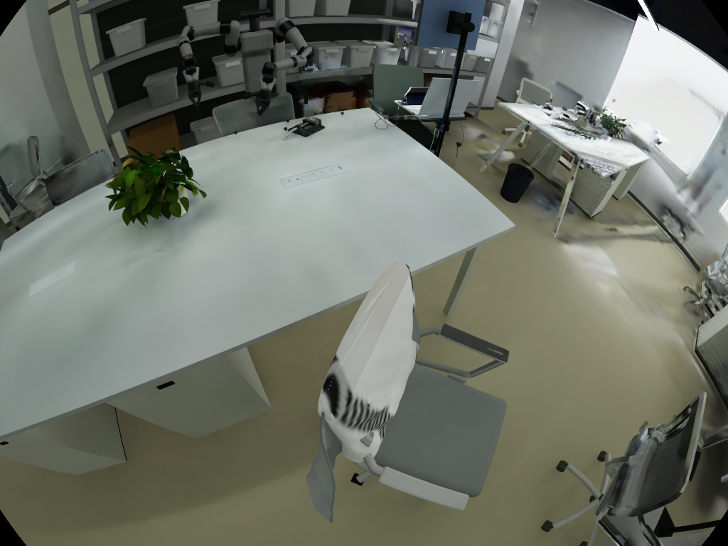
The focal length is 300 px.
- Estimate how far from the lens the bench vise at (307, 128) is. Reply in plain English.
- Looks like 1378 millimetres.
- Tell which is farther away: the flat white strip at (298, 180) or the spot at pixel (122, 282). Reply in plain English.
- The flat white strip at (298, 180), I'd say.
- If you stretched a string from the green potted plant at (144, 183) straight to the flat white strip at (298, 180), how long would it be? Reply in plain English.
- ~593 millimetres
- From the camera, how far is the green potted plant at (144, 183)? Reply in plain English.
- Depth: 715 millimetres.
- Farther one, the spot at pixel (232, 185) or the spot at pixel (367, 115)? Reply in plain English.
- I think the spot at pixel (367, 115).
